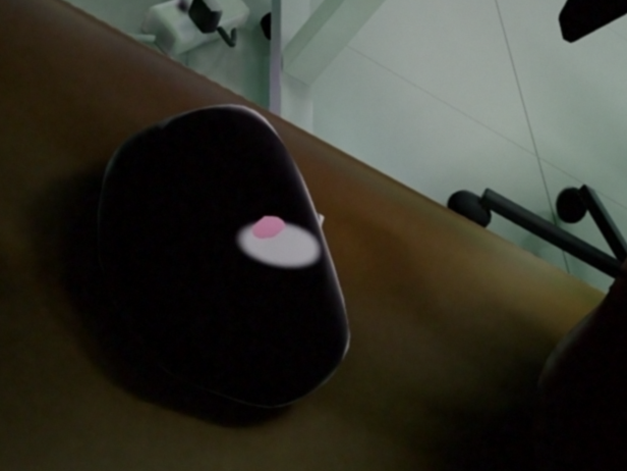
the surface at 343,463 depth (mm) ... 462
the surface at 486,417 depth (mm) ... 534
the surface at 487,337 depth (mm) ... 574
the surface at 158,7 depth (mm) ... 1992
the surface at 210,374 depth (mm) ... 425
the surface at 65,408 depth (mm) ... 399
